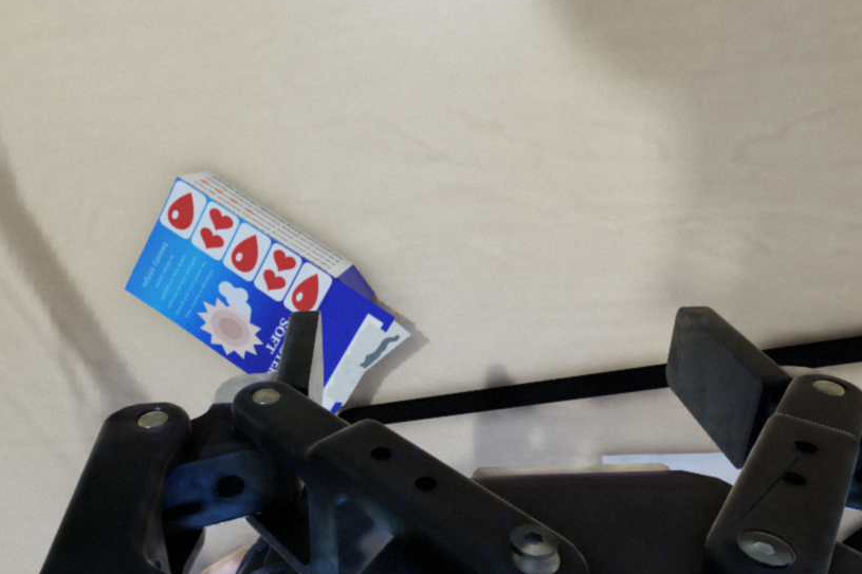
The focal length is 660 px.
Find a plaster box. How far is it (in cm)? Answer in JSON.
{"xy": [245, 281], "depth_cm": 33.9}
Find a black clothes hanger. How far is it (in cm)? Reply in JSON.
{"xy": [409, 407], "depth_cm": 36.6}
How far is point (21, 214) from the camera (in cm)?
40.3
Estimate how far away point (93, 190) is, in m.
0.385
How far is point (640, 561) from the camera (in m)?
0.081
